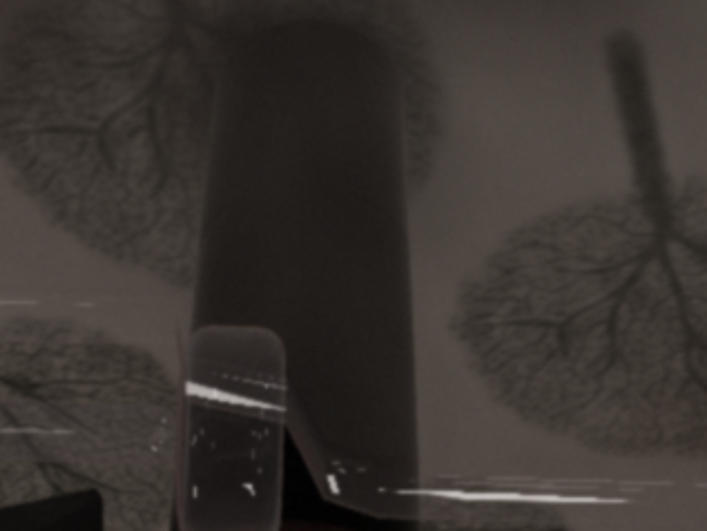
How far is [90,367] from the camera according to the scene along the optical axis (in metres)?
0.200

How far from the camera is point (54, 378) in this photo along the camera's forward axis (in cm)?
20.1

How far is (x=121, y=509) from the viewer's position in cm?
22.1

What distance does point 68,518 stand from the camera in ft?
0.374

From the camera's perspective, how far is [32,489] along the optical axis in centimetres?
21.7

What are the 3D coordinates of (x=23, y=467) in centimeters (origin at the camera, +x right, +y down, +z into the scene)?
(-4.6, 2.8, 21.4)

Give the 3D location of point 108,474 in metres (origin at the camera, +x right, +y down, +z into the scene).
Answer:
(-0.034, 0.029, 0.215)

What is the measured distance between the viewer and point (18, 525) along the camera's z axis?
11.0 centimetres

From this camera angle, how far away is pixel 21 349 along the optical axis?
198 mm

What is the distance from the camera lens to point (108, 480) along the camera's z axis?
0.216m

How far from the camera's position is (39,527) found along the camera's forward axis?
0.110m

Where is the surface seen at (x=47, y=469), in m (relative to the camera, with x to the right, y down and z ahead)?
(-0.042, 0.028, 0.214)
